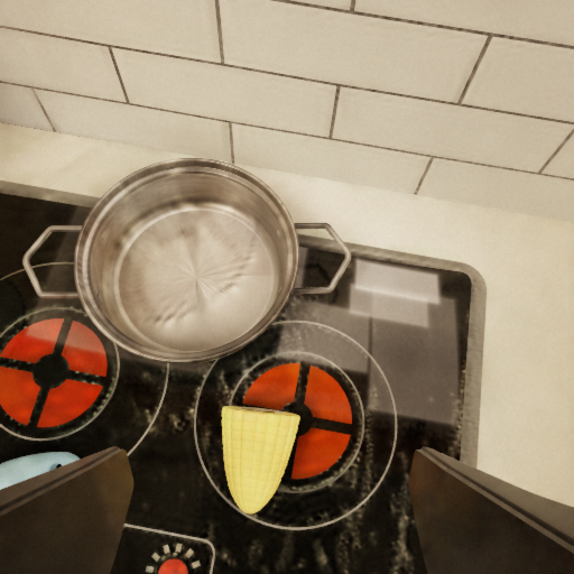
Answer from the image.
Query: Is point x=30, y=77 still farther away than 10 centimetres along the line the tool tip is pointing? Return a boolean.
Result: True
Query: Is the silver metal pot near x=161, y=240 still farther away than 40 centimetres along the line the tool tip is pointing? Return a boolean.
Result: False
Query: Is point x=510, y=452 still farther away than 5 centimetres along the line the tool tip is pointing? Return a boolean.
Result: True
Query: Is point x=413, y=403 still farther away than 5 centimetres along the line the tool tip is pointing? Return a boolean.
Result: True
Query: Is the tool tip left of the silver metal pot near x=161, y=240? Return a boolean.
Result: False
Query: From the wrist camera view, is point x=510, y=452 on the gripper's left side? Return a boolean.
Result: False
